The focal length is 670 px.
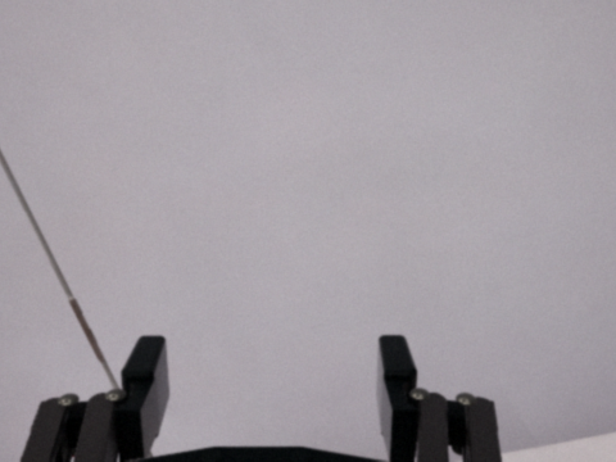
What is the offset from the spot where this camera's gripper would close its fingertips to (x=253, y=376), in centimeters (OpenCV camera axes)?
(-2.3, 4.9, 21.7)

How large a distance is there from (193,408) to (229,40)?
220mm

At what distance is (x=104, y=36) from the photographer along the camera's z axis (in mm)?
343

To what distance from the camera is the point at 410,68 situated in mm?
317

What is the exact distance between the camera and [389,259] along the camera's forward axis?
349 mm

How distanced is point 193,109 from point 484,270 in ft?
0.562

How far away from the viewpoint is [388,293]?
356mm

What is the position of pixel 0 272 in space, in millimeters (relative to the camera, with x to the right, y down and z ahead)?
(-188, 25, 405)

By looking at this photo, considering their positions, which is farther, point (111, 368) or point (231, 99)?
point (111, 368)

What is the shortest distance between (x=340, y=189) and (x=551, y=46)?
0.390 feet

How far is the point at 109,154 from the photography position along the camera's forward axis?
0.364 metres

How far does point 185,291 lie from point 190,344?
3.4cm

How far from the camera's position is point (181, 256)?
1.231ft

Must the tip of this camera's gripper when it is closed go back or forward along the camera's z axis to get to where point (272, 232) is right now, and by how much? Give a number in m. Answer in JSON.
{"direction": "forward", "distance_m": 0.184}

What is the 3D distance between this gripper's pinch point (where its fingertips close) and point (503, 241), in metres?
0.195

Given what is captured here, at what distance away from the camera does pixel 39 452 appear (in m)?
0.131

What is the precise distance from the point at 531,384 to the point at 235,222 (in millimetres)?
180

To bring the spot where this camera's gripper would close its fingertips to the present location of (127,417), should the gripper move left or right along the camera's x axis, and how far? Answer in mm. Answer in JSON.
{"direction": "left", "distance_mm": 30}

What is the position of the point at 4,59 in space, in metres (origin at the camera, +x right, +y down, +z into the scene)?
(-0.164, -0.093, 0.360)

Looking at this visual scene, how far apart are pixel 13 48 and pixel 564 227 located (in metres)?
0.301

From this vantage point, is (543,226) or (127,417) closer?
(127,417)

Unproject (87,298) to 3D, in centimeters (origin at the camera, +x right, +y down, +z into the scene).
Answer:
(-13.2, 4.0, 39.8)

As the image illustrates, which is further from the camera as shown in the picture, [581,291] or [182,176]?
[182,176]

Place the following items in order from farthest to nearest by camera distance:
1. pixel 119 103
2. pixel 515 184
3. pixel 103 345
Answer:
pixel 103 345 > pixel 119 103 > pixel 515 184

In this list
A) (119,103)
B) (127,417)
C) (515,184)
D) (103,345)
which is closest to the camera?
(127,417)

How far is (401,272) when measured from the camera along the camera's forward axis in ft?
1.149

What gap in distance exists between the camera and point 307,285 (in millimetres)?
364
